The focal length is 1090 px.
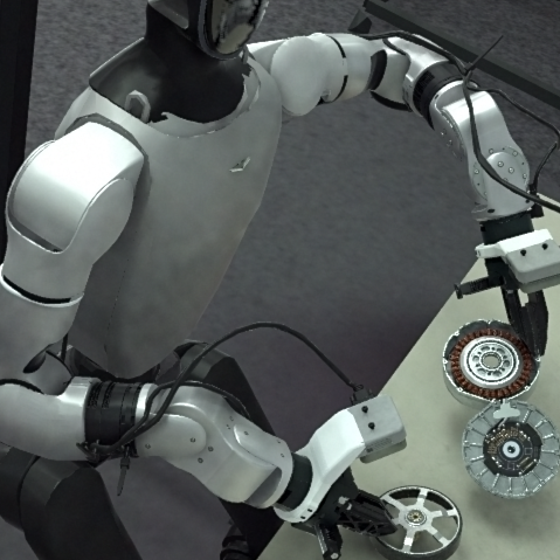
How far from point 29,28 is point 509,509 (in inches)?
39.77

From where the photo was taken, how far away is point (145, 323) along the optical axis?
971 millimetres

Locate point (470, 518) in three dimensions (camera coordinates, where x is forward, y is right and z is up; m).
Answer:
(1.045, 0.183, -0.230)

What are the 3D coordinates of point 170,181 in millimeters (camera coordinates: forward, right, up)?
(861, -86, 77)

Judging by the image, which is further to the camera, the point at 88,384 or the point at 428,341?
the point at 428,341

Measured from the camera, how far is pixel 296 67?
39.69 inches

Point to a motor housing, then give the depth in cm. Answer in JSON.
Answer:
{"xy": [491, 454], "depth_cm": 103.4}

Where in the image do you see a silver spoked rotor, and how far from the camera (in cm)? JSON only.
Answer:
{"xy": [403, 557], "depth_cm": 96.3}

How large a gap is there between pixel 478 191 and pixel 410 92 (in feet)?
0.453

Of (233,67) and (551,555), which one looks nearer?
(233,67)

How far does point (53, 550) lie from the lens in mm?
1074

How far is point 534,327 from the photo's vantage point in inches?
42.06

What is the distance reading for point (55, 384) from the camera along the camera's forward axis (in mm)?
902

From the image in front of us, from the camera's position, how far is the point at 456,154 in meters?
1.071

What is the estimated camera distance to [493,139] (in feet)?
3.389

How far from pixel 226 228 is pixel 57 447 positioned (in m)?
0.234

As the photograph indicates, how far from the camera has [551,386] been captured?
1.221 m

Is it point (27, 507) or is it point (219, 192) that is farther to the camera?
point (27, 507)

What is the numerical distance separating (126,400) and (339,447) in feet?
0.589
